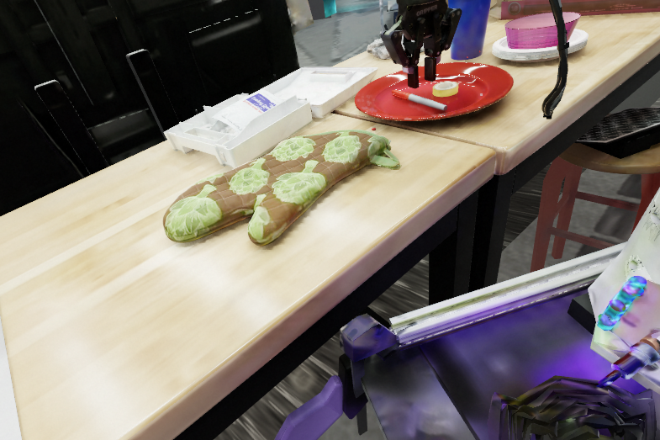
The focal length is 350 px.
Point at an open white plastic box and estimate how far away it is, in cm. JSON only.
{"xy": [276, 123], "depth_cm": 61.8}
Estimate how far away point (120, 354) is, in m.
0.34
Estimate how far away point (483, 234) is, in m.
0.58
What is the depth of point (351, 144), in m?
0.51
